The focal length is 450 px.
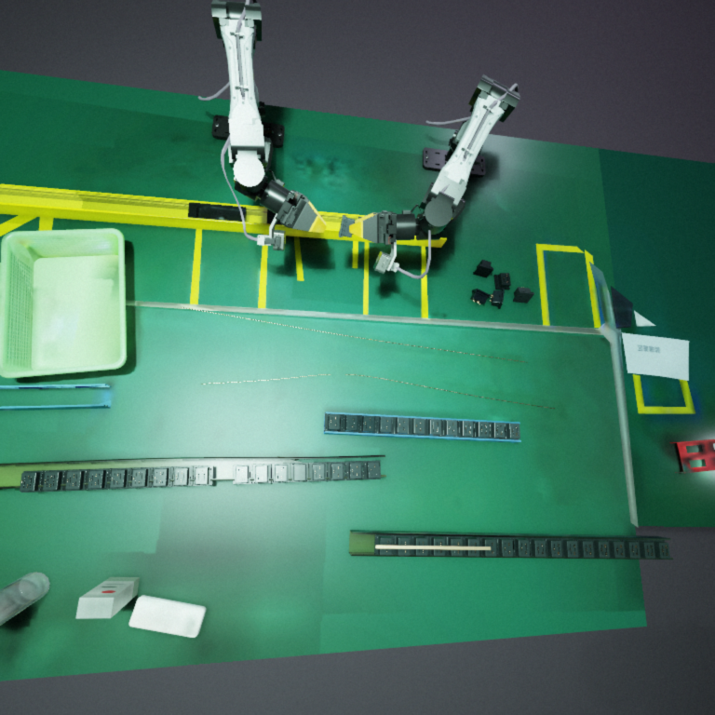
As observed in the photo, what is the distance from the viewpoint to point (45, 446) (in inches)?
40.18

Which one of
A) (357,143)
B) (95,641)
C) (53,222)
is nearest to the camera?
(95,641)

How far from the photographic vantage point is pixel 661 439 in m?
1.286

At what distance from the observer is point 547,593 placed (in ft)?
3.713

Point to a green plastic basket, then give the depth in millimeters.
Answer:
[60, 283], 1107 millimeters

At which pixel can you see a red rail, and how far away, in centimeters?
(687, 468), 124.4 centimeters

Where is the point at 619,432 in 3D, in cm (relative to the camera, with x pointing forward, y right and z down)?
(127.0, 74.7, 21.4)

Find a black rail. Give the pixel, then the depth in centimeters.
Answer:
[256, 474], 101.9 centimeters

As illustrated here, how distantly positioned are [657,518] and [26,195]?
6.174 feet

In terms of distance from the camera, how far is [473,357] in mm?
1249

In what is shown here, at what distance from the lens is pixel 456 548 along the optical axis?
3.434ft

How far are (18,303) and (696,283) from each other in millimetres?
1931

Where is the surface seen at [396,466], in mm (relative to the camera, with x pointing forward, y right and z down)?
(1142, 99, 280)

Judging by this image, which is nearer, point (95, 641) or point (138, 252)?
point (95, 641)

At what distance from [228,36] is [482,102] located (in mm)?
518

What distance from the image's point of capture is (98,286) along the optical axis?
1.120m

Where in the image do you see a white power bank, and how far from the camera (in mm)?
[167,610], 965 mm

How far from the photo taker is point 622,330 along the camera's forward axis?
4.429 feet

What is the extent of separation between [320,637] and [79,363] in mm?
859

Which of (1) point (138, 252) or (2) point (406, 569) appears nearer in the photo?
(2) point (406, 569)

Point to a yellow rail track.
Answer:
[16,202]

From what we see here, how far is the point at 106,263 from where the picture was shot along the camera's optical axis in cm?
113.7
